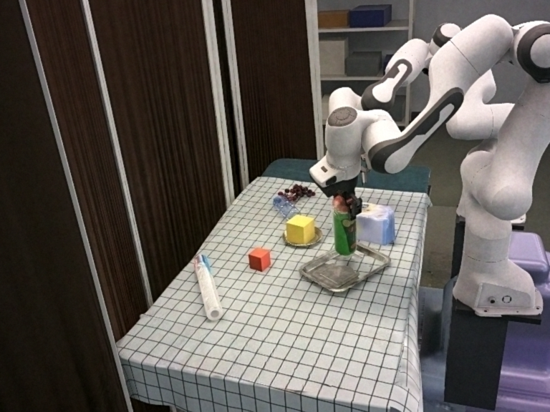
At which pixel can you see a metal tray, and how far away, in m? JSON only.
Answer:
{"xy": [334, 282], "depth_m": 1.567}

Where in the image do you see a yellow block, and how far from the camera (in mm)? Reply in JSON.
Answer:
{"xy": [304, 232], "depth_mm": 1746}

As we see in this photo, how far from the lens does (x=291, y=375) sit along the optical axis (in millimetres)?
1242

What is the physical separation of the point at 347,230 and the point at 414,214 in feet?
1.592

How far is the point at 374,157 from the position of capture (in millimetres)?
1232

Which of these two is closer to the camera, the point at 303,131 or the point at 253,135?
the point at 253,135

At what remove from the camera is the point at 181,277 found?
5.425 ft

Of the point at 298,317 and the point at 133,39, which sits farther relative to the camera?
the point at 133,39

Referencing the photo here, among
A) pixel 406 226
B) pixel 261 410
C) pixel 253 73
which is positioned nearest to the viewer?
pixel 261 410

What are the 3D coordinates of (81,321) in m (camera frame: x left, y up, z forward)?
(0.421, -0.251, 1.155)

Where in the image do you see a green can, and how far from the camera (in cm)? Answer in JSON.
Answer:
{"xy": [349, 239], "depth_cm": 155.4}

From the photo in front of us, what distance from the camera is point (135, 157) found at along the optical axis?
5.468 feet

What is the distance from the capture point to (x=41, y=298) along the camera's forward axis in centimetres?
105.1

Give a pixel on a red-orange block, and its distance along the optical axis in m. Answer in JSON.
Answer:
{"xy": [262, 260], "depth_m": 1.635}

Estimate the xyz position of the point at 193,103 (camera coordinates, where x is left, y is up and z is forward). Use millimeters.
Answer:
(284, 356, 1841)

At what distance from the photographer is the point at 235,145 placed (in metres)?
2.525

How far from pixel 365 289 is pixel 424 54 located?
2.841 ft

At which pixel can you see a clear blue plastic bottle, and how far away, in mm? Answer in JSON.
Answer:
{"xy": [278, 202], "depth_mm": 1968}

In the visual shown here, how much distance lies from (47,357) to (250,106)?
5.497 ft

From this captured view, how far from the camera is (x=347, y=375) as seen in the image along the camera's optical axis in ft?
4.040

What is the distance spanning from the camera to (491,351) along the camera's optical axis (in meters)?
1.438

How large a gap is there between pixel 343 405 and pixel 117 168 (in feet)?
3.049
